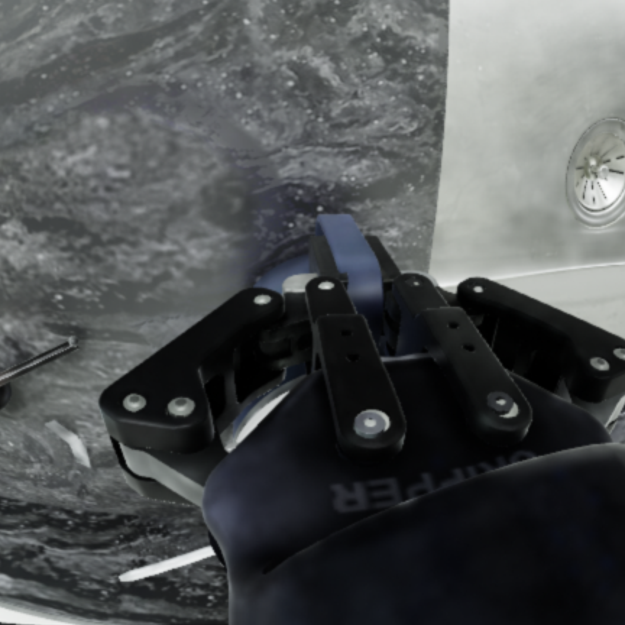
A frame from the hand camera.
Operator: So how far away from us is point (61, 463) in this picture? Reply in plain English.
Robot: Point (61, 463) has a depth from the camera of 11.8 in.
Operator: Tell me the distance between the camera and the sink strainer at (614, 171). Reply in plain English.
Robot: The distance from the camera to the sink strainer at (614, 171) comes out to 15.9 in.
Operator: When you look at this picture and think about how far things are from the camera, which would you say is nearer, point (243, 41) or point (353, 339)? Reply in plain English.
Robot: Between point (243, 41) and point (353, 339), the one that comes first in depth is point (353, 339).
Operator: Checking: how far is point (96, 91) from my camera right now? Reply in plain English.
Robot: The depth at point (96, 91) is 6.7 in.
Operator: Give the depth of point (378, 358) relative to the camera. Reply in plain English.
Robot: Point (378, 358) sits 3.7 in from the camera.
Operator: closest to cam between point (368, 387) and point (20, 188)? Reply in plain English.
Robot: Weighing point (368, 387) against point (20, 188) for camera distance, the nearer is point (368, 387).
